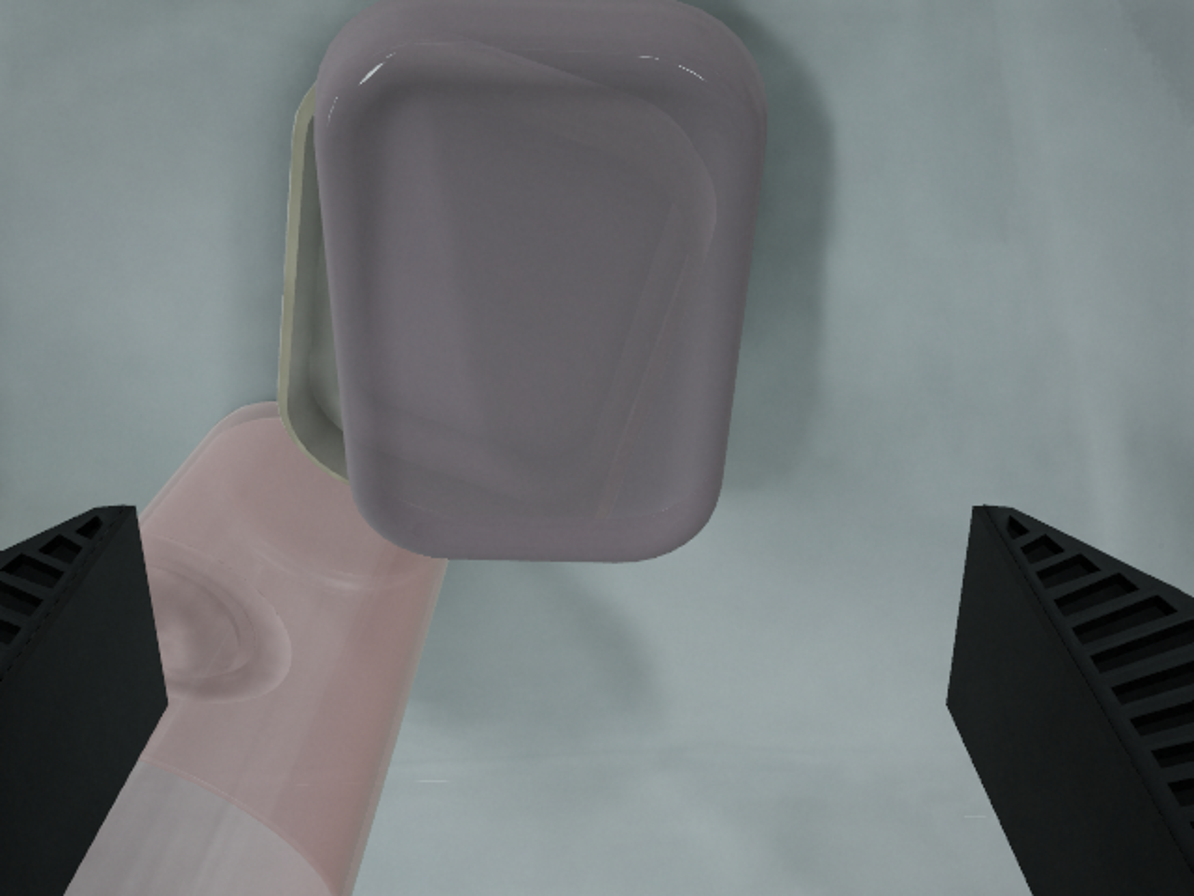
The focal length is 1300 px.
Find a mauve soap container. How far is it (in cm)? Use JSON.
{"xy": [581, 398], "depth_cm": 21.7}
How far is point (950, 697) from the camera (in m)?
0.15
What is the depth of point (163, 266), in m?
0.27
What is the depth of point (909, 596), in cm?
28.0
